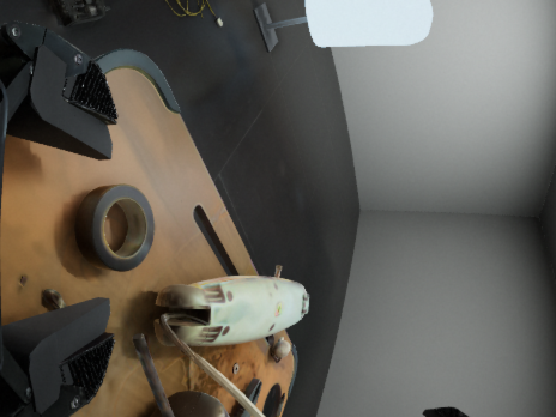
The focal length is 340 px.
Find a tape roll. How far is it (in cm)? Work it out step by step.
Position in the image: (131, 204)
Edges: (114, 184), (114, 270)
Size in pixels = 270 - 184 = 86 px
Physical size ≈ 5.3 cm
Distance from the camera = focal length * physical size / size in pixels = 340 * 5.3 / 86 = 21.0 cm
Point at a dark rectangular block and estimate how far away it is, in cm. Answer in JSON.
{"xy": [71, 0], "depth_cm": 59.7}
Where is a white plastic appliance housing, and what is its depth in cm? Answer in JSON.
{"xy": [255, 301], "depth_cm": 32.6}
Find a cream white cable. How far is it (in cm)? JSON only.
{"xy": [251, 405], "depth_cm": 16.6}
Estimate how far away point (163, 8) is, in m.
0.927
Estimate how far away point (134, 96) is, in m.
0.230
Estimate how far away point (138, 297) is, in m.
0.247
